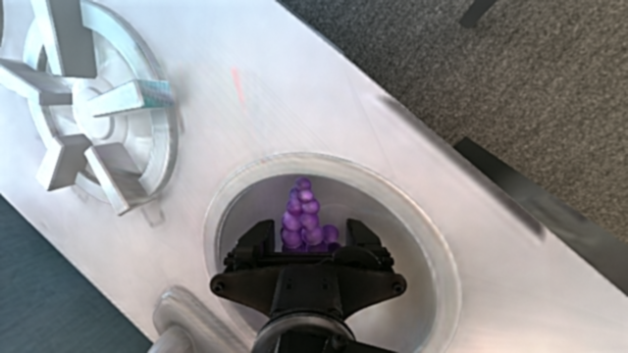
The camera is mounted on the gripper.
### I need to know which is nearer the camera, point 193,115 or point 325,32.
Point 193,115

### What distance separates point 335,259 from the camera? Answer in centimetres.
~13 cm

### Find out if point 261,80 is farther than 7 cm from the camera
Yep

